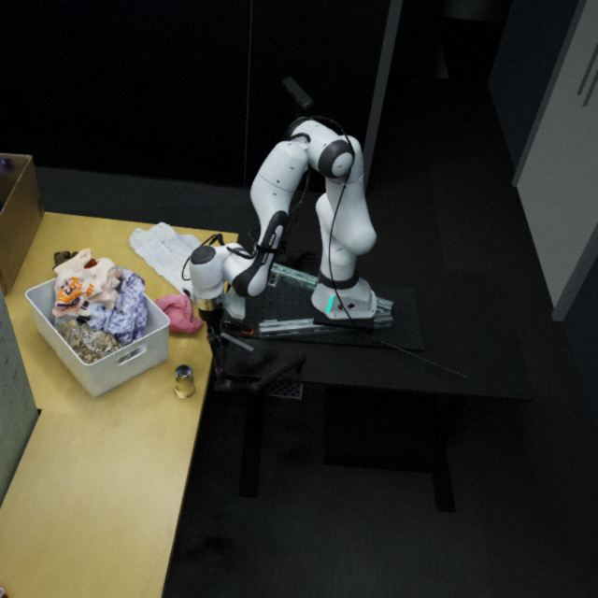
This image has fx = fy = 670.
camera range to the steel cup at (188, 385): 1.99 metres.
point (581, 590) vs the white storage box at (153, 355) nearer: The white storage box at (153, 355).
the light peach cloth at (102, 281) depth: 2.05 metres.
depth reading for point (460, 474): 2.78 metres.
point-to-point distance the steel cup at (188, 385)–the white storage box at (153, 355): 0.16 metres.
point (384, 320) z distance from camera: 2.27 metres.
